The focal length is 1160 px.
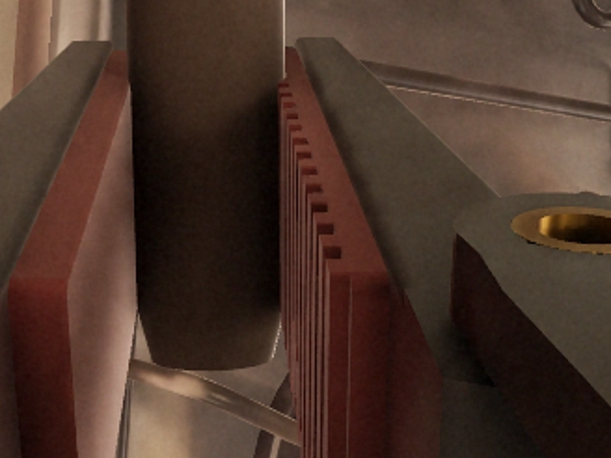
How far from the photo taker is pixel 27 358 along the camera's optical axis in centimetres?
5.9

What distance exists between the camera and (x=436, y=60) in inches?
14.56

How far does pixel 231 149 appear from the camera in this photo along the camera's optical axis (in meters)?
0.104

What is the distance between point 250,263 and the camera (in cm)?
10.5

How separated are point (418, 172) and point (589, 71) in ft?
1.155

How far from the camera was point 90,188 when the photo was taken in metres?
0.074

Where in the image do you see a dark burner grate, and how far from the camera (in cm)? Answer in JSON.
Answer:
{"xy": [524, 99], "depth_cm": 33.6}

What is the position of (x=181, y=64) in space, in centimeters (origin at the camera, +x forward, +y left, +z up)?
(10.2, 1.1, 1.5)

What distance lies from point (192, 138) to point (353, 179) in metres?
0.031

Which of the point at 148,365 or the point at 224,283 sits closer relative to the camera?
the point at 224,283

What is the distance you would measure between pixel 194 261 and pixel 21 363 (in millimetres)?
45

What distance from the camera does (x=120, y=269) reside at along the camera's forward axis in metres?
0.091

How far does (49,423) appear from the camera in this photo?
60 mm

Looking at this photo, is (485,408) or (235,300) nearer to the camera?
(485,408)

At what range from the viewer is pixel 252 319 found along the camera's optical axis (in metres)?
0.106

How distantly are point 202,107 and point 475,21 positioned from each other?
28.9 centimetres

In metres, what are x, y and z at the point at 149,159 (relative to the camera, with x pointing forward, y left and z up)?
(0.105, 0.014, 0.006)

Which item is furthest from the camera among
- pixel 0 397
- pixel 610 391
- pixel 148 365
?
pixel 148 365
